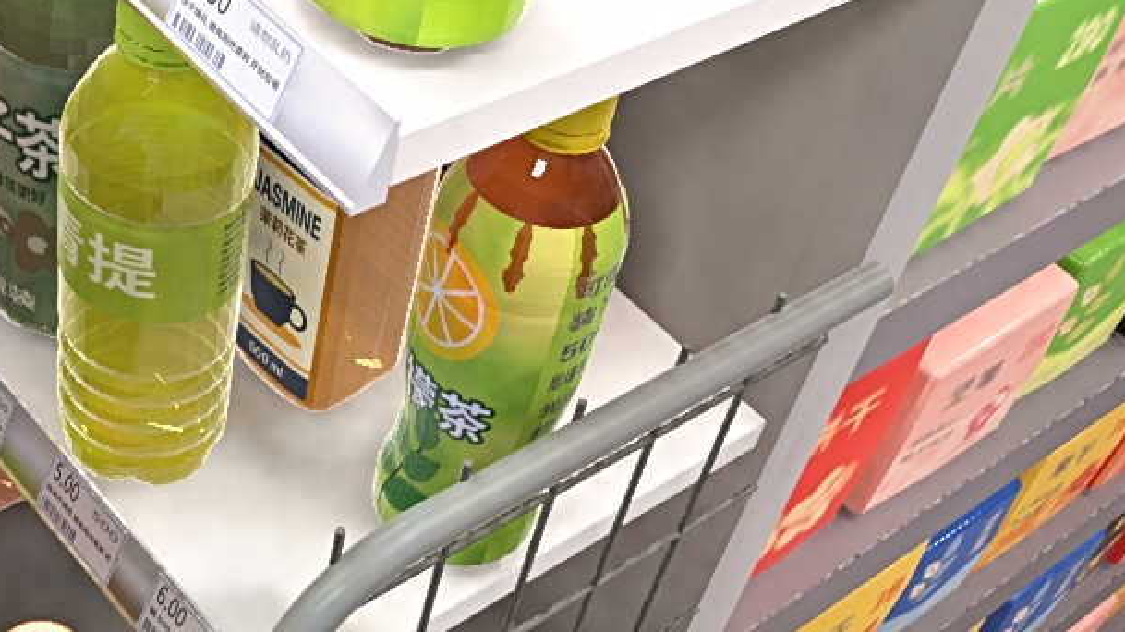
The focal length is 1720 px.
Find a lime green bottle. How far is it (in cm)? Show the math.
Location: (143, 156)
Opposite edges: (57, 256), (243, 277)
Size in pixels = sqrt((243 - 57)^2 + (277 - 256)^2) = 187 px
Real size: about 6.3 cm
Distance from the camera = focal length * real size / size in pixels = 1720 * 6.3 / 187 = 57.9 cm
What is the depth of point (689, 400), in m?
0.60
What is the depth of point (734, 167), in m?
0.70
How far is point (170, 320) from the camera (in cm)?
58.4
